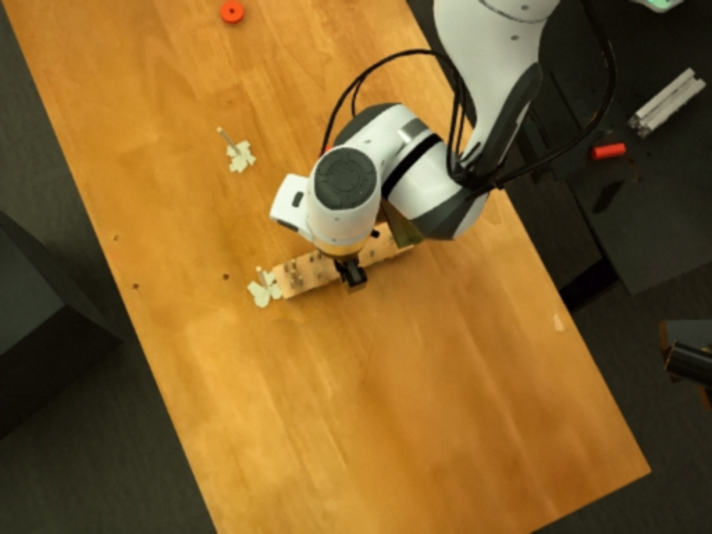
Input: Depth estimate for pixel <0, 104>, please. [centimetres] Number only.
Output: 203
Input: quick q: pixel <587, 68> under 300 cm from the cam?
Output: Yes.
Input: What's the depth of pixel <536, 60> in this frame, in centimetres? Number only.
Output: 84
